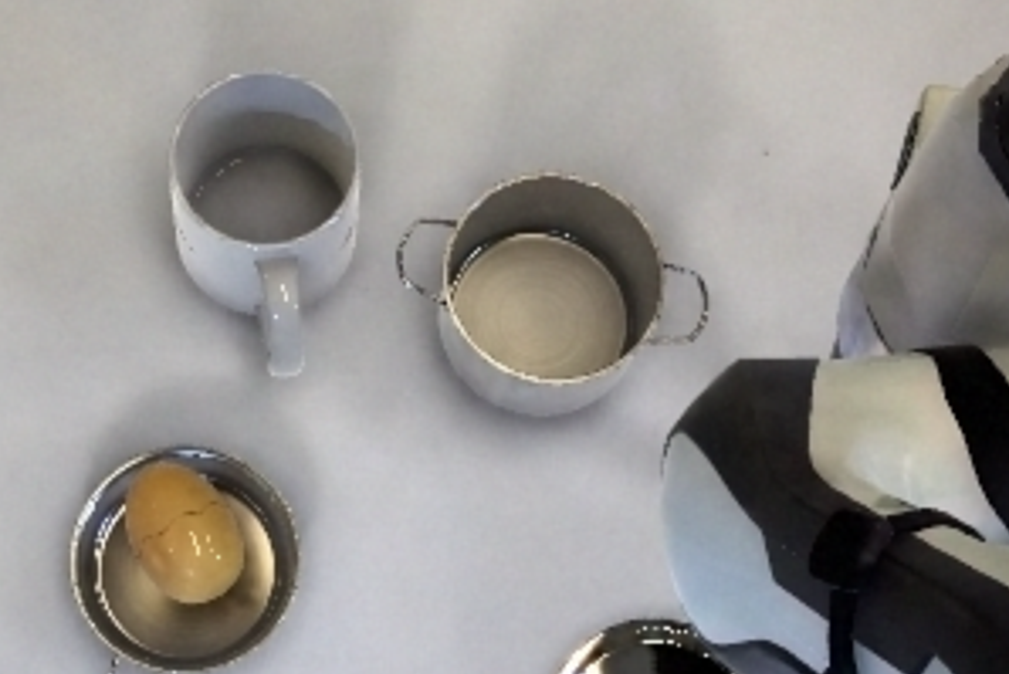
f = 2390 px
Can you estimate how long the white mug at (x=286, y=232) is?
0.130 m
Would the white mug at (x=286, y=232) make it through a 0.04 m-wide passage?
no
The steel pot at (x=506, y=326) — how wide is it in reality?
0.105 m
